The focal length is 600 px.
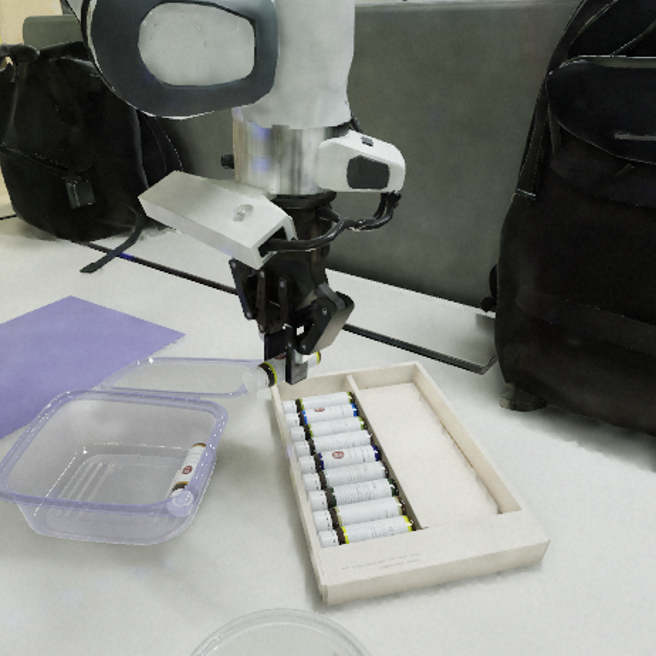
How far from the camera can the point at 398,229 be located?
3.138ft

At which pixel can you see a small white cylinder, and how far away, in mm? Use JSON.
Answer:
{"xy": [388, 490], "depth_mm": 527}

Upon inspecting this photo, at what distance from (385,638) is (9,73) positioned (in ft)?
3.885

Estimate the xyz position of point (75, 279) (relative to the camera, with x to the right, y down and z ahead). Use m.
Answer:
(-0.435, -0.084, 1.025)

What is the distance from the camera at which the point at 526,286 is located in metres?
0.713

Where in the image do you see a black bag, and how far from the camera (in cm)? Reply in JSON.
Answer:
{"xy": [54, 173], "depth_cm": 114.7}

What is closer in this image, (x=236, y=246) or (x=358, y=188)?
(x=236, y=246)

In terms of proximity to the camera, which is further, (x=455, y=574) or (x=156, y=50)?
(x=455, y=574)

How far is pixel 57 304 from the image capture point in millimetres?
927

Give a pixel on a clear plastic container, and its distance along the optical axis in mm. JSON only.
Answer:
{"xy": [74, 473], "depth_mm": 582}

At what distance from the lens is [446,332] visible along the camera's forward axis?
0.834 meters

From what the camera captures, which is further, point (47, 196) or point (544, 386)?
point (47, 196)

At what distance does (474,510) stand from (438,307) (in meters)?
0.419

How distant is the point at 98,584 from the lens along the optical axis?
0.467m

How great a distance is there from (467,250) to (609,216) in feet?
0.976

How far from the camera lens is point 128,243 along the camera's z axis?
1.171 meters

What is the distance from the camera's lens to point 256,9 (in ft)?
1.187

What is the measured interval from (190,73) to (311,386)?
40.0 centimetres

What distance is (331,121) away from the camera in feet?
1.387

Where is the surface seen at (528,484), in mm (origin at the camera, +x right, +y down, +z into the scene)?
(187, 147, 567)

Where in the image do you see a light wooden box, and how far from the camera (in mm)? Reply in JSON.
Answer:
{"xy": [426, 433], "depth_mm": 633}
